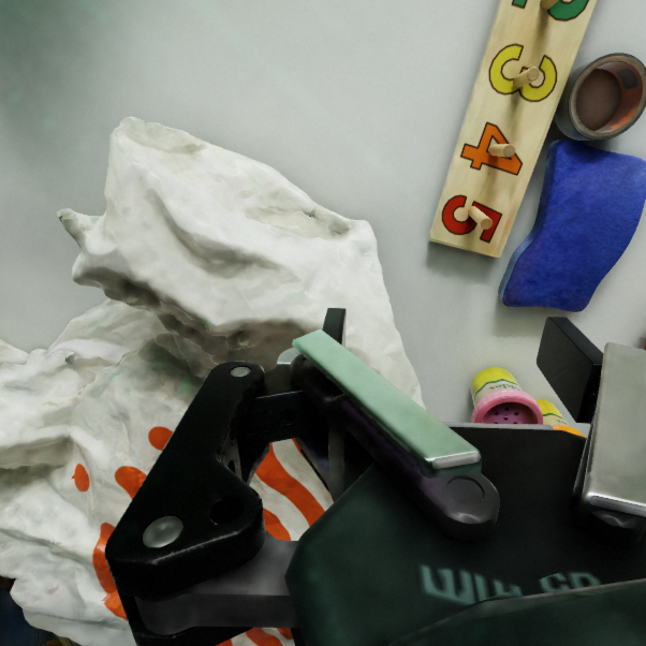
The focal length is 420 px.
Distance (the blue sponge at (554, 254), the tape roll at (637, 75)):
112 millimeters
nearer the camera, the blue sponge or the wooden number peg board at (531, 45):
the wooden number peg board
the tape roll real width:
48 millimeters
